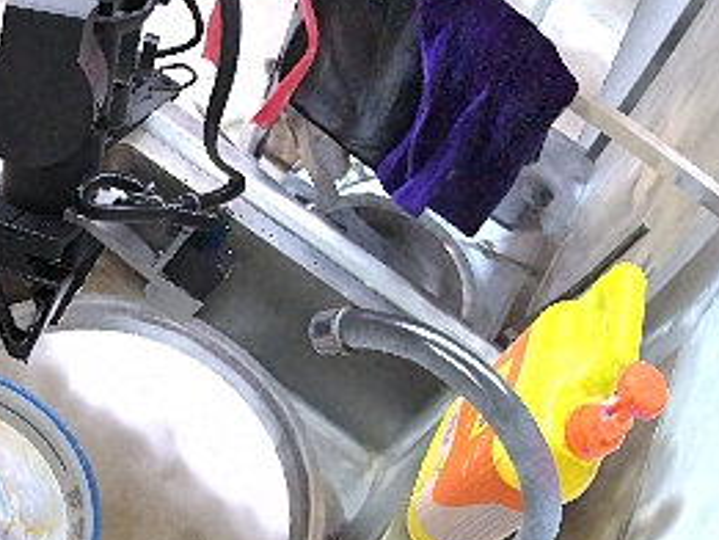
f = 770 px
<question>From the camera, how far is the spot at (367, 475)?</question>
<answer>829 millimetres</answer>
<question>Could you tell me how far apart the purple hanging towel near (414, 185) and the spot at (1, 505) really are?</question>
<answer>437 millimetres</answer>
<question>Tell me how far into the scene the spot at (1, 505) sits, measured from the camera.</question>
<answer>494 millimetres</answer>
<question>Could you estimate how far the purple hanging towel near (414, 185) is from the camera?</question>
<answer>692 millimetres</answer>
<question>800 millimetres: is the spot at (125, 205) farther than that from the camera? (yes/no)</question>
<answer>no</answer>
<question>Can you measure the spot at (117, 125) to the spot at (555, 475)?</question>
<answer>538 millimetres</answer>
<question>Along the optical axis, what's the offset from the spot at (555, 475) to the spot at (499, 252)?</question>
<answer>1162 millimetres</answer>
